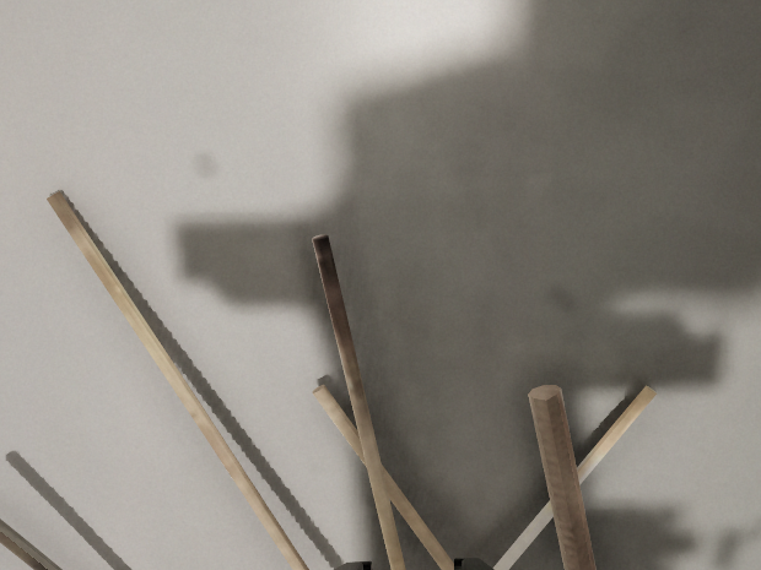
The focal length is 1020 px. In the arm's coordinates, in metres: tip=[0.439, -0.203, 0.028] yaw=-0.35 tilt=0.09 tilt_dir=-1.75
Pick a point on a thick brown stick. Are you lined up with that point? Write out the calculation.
Thick brown stick: pixel (577, 530)
Where the gripper would land: (415, 406)
Offset right in the picture ≈ 0.035 m
Offset up in the picture ≈ -0.024 m
Picture right, in the arm's axes = (cos(yaw), sin(yaw)) = (cos(-0.35), sin(-0.35)) = (0.939, -0.343)
Picture up, in the arm's axes = (-sin(yaw), cos(yaw)) = (0.343, 0.939)
Move = offset right × picture right + offset up × picture up = 0.035 × (0.939, -0.343) + (-0.024) × (0.343, 0.939) = (0.025, -0.035) m
Target = tip + move = (0.439, -0.203) + (0.025, -0.035) = (0.464, -0.238) m
Length of the move = √(0.025² + (-0.035)²) = 0.043 m
Lined up (within 0.02 m)? 0.043 ≥ 0.02, so no
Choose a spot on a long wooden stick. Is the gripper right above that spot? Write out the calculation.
Long wooden stick: pixel (379, 498)
Where the gripper would land: (415, 406)
Offset right in the picture ≈ -0.008 m
Offset up in the picture ≈ -0.018 m
Picture right, in the arm's axes = (cos(yaw), sin(yaw)) = (cos(-0.35), sin(-0.35)) = (0.939, -0.343)
Picture up, in the arm's axes = (-sin(yaw), cos(yaw)) = (0.343, 0.939)
Move = offset right × picture right + offset up × picture up = -0.008 × (0.939, -0.343) + (-0.018) × (0.343, 0.939) = (-0.014, -0.014) m
Target = tip + move = (0.439, -0.203) + (-0.014, -0.014) = (0.425, -0.217) m
Length of the move = √((-0.014)² + (-0.014)²) = 0.01980 m
Lined up (within 0.02 m)? 0.01980 < 0.02, so yes
